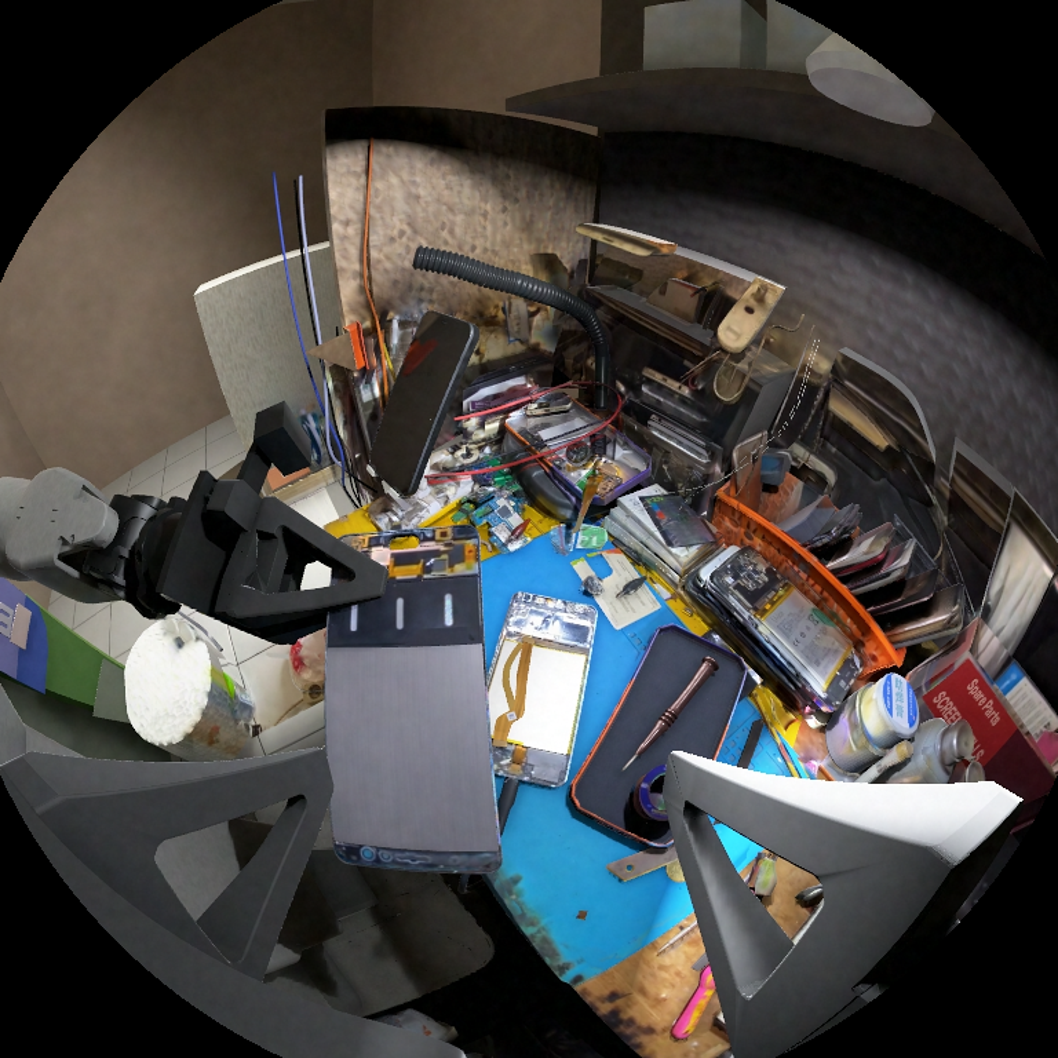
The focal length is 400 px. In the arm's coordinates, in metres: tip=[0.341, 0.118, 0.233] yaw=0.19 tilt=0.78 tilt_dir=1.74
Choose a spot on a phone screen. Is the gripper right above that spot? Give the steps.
Phone screen: at (429, 715)
Where the gripper would land: (511, 815)
Offset right in the image ~ -0.032 m
Offset up in the image ~ 0.036 m
Image right, in the arm's axes = (cos(yaw), sin(yaw)) = (cos(0.19), sin(0.19)) = (0.982, 0.189)
Image up, in the arm's axes = (-sin(yaw), cos(yaw)) = (-0.189, 0.982)
Move = offset right * image right + offset up * image up = -0.032 * (0.982, 0.189) + 0.036 * (-0.189, 0.982) = (-0.038, 0.029) m
New position = tip + move = (0.341, 0.118) + (-0.038, 0.029) = (0.303, 0.147) m
Distance to move = sqrt((-0.038)**2 + 0.029**2) = 0.048 m
Lined up (within 0.02 m)? 0.048 >= 0.02, so no
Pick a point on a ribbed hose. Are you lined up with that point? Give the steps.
Ribbed hose: at (521, 289)
Where the gripper would land: (511, 815)
Offset right in the image ~ 0.004 m
Offset up in the image ~ 0.334 m
Image right, in the arm's axes = (cos(yaw), sin(yaw)) = (cos(0.19), sin(0.19)) = (0.982, 0.189)
Image up, in the arm's axes = (-sin(yaw), cos(yaw)) = (-0.189, 0.982)
Move = offset right * image right + offset up * image up = 0.004 * (0.982, 0.189) + 0.334 * (-0.189, 0.982) = (-0.059, 0.329) m
New position = tip + move = (0.341, 0.118) + (-0.059, 0.329) = (0.282, 0.447) m
Distance to move = sqrt((-0.059)**2 + 0.329**2) = 0.334 m
Lined up (within 0.02 m)? 0.334 >= 0.02, so no
